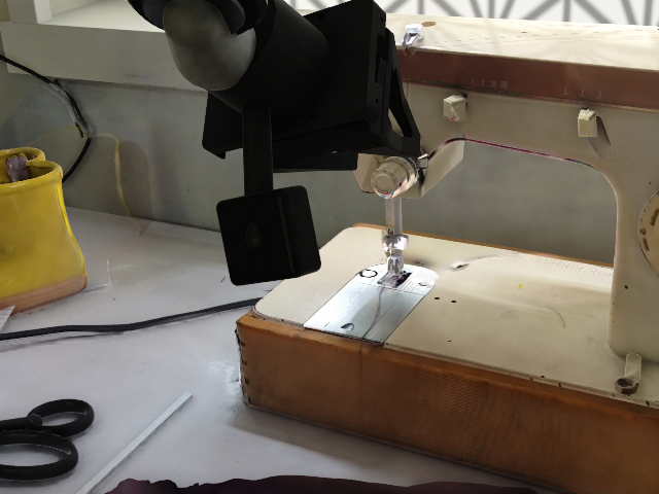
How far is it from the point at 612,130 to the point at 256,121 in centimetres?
24.3

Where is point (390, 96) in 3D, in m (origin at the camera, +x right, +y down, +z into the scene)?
(0.033, -0.082, 0.530)

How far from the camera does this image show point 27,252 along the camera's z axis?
89.0 centimetres

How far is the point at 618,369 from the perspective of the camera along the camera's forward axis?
632 mm

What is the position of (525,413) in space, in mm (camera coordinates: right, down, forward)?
(127, 108, 631)

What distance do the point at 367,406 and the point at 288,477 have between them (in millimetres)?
85

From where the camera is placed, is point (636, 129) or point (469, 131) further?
point (469, 131)

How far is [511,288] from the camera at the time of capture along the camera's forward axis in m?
0.743

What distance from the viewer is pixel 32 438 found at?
71.0 cm

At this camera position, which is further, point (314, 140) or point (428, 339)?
point (428, 339)

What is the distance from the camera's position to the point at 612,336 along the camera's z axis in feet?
2.117

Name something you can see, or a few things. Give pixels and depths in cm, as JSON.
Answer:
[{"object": "off-white ring-ended rod", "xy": [635, 362], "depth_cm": 62.7}, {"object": "black scissors", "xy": [23, 426], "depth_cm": 72.4}, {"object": "thin white strip", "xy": [157, 423], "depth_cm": 72.9}, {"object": "black power cord", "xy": [228, 307], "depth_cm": 89.0}]

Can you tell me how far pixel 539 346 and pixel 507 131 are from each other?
0.150 m

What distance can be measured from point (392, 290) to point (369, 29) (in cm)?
31.3

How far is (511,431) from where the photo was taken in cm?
64.2

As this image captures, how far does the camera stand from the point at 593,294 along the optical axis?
2.386 feet

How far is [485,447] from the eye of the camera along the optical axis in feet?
2.158

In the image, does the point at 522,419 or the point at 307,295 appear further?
the point at 307,295
